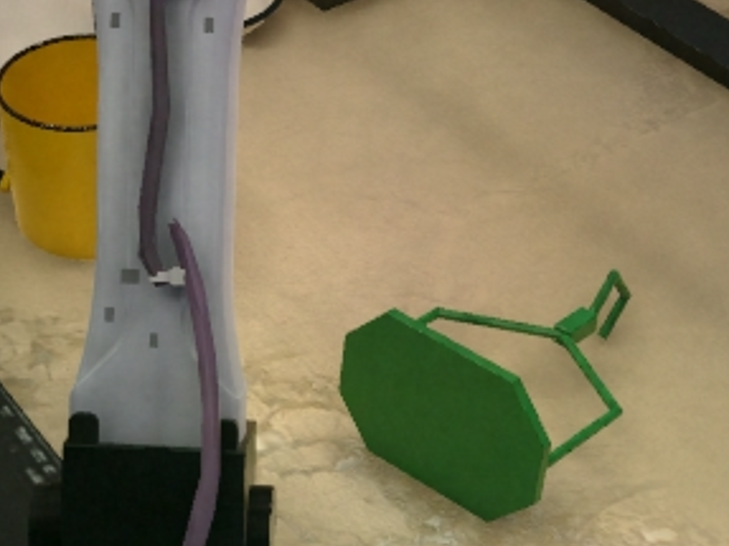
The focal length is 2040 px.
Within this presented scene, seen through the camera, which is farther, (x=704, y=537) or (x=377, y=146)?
(x=377, y=146)

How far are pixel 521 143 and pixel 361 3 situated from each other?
6.92 inches

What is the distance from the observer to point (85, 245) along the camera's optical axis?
107.1cm

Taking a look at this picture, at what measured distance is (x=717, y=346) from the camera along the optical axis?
3.384ft

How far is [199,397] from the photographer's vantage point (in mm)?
714

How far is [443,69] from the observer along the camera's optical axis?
122.6cm

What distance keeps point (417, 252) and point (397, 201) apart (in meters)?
0.05

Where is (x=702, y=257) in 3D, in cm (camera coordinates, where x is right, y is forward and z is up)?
(18.1, 108.8, 0.8)

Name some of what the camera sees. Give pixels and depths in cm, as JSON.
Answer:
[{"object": "swing", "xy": [448, 425], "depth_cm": 92.6}, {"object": "hanging rack", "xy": [671, 13], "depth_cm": 124.8}]

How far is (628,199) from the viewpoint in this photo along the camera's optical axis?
3.699 ft

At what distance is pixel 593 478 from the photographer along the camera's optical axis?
3.140 feet

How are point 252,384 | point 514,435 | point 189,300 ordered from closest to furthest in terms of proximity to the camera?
point 189,300
point 514,435
point 252,384

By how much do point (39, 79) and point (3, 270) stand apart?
10.5 cm

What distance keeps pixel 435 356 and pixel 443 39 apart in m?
0.38

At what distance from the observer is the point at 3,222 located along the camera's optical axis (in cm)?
110.6

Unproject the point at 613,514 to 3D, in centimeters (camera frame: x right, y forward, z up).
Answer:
(11.5, 93.9, -11.2)

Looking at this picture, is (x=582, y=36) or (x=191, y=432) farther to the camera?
(x=582, y=36)

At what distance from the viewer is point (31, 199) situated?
41.83 inches
